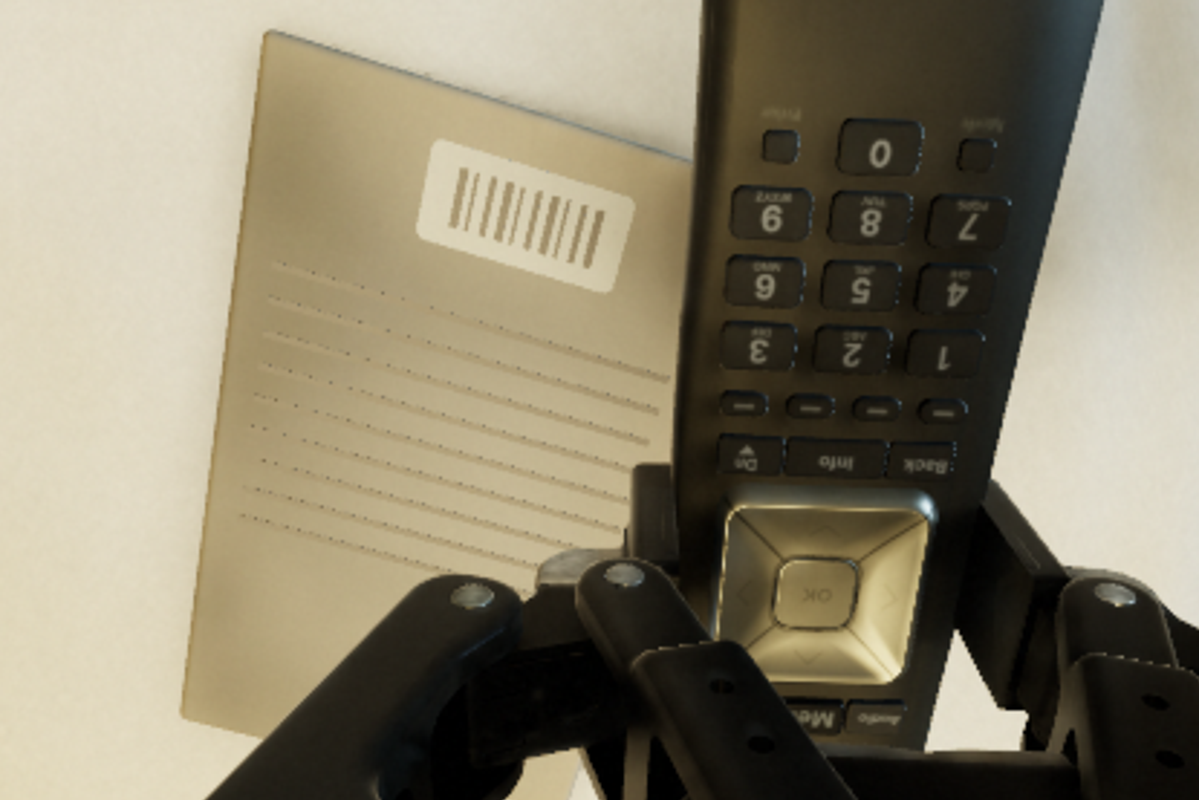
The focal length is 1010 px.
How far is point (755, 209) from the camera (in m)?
0.132
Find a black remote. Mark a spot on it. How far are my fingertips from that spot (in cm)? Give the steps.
Where the fingertips would meet: pixel (805, 513), depth ≈ 17.2 cm
Black remote: pixel (859, 278), depth ≈ 13.6 cm
Ahead = object depth − fingertip depth = 13.6 − 17.2 = -3.6 cm
Right of the fingertips ≈ 0.2 cm
Down from the fingertips ≈ -3.1 cm
Straight-line distance = √(ahead² + right² + down²) = √((-3.6)² + 0.2² + (-3.1)²) = 4.8 cm
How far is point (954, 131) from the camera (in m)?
0.129
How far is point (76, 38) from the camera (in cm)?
20.1
